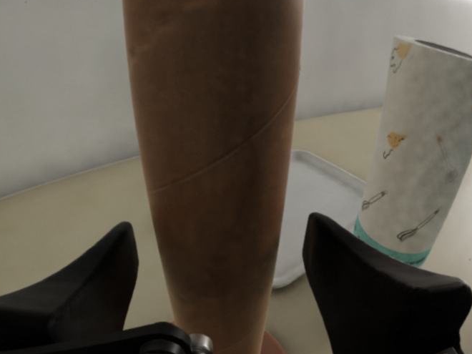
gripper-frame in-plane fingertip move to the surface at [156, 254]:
Left: 6.7cm; down: 14.2cm.
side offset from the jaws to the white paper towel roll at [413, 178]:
Right: 14.3cm.
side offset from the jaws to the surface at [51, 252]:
Left: 20.4cm.
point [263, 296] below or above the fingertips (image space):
Below.
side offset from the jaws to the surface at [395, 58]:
Right: 12.6cm.
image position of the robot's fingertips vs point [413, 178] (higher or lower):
Lower.
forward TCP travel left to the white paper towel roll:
7.5cm.
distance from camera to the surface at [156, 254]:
35.0cm.
